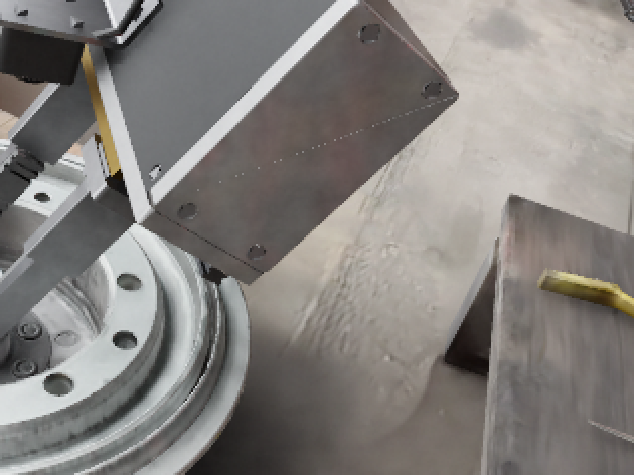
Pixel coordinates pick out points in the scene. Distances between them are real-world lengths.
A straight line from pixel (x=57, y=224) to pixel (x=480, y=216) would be 18.8 inches long.
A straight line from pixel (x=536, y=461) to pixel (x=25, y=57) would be 10.6 inches long.
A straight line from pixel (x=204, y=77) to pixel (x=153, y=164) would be 1.0 inches long.
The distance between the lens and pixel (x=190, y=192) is 9.1 inches.
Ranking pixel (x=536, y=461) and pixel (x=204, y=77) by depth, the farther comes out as pixel (x=536, y=461).
